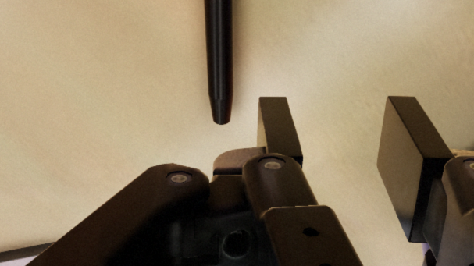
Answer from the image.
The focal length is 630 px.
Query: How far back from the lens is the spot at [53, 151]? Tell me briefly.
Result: Roughly 27.1cm.
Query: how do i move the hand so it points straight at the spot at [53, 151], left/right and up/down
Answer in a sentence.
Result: It needs 10.1cm left and 5.0cm down.
